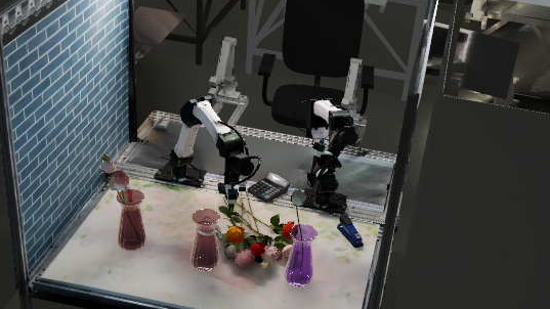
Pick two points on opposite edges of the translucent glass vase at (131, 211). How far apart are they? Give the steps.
Physical size ≈ 22.9 cm
Edges: (131, 189), (131, 251)
Apparent size = 251 − 189 = 62 px
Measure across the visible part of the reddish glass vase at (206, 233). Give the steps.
Physical size ≈ 22.5 cm
Edges: (205, 270), (208, 208)
Apparent size = √((208 − 205)² + (270 − 208)²) = 62 px
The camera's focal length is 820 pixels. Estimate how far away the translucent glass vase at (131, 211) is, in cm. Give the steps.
Distance = focal length × physical size ÷ apparent size = 820 × 22.9 ÷ 62 = 302.9 cm
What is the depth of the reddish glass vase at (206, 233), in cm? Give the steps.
Distance = focal length × physical size ÷ apparent size = 820 × 22.5 ÷ 62 = 297.6 cm
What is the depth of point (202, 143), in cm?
373.3
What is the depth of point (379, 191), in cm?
354.6
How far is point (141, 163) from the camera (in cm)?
354.2
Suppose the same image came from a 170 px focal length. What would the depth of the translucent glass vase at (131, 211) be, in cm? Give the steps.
Distance = focal length × physical size ÷ apparent size = 170 × 22.9 ÷ 62 = 62.8 cm
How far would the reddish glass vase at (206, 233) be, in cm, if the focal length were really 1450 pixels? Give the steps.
Distance = focal length × physical size ÷ apparent size = 1450 × 22.5 ÷ 62 = 526.2 cm
